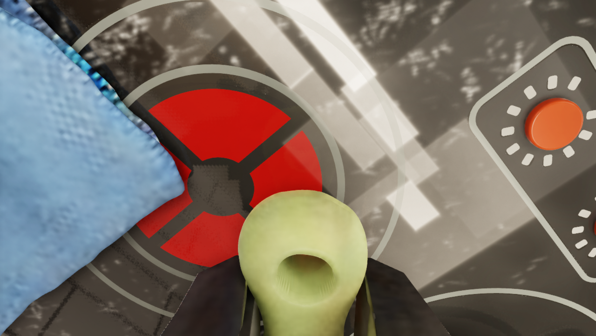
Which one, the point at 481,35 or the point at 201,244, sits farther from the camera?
the point at 201,244

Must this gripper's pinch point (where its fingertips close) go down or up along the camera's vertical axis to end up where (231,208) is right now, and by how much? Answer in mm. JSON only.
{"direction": "up", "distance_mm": 18}

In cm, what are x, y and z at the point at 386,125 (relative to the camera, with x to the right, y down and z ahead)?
(2.1, -1.0, 9.7)

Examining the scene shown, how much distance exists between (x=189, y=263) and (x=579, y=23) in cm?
10.8

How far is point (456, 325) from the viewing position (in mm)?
122

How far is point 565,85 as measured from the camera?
9.2 cm

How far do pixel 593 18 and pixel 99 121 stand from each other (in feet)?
0.350

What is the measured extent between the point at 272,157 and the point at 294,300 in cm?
3.7

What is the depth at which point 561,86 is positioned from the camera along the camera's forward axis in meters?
0.093

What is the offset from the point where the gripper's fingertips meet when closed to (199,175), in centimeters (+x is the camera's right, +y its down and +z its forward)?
(-2.5, -2.7, 1.1)

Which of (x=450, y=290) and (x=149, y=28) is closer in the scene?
(x=149, y=28)

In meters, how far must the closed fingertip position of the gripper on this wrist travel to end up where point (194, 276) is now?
0.038

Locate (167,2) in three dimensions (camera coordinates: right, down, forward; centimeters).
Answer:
(-2.7, -3.4, 8.5)

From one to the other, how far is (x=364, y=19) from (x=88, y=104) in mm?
61

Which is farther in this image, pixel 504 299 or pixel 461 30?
pixel 504 299

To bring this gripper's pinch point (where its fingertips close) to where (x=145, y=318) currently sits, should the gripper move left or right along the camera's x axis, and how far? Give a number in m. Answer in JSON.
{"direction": "left", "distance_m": 0.046}

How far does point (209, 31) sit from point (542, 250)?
101 millimetres

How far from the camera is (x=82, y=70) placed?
8.7 cm

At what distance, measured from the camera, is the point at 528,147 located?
99mm

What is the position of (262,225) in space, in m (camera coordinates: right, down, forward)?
(-0.006, 0.010, 0.071)

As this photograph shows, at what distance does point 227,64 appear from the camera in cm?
9.1

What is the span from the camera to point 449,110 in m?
0.095

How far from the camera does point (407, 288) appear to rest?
3.00 inches

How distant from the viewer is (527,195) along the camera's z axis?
10.4 cm

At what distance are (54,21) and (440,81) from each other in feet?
0.275
